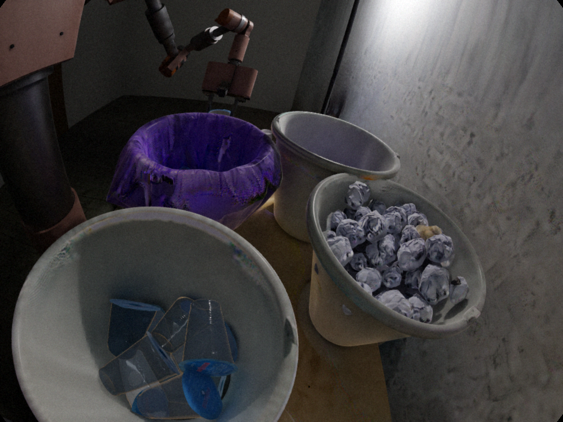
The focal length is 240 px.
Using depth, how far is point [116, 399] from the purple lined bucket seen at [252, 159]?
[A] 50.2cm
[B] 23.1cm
A
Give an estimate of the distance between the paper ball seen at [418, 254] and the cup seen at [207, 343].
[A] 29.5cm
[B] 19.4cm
A
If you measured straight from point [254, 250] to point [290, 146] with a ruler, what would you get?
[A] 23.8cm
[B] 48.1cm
A
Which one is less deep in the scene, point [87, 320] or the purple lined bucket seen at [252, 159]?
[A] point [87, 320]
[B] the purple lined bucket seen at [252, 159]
A
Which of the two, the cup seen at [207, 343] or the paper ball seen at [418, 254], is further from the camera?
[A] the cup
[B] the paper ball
B
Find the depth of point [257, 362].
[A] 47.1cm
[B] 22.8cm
B
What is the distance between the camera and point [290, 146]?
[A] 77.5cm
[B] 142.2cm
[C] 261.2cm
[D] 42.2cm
D
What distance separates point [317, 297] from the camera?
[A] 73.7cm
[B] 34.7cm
B
